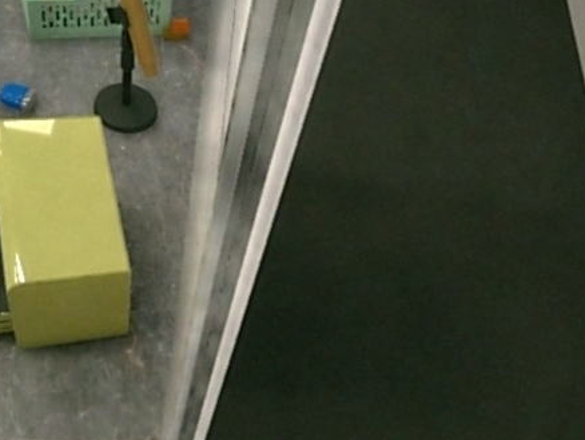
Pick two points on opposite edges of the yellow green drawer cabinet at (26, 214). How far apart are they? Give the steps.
Physical span: about 32.8 cm
Endpoints: (20, 119), (35, 347)
Span in pixels = sqrt((35 - 20)^2 + (347 - 119)^2) = 228 px
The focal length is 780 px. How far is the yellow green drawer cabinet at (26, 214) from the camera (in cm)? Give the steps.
Depth = focal length * physical span / span in pixels = 780 * 32.8 / 228 = 112.2 cm
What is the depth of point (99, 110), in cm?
138.7
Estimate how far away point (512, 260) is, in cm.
250.8
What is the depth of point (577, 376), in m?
2.349
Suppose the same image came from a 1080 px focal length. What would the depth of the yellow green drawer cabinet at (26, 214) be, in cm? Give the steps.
Depth = focal length * physical span / span in pixels = 1080 * 32.8 / 228 = 155.4 cm
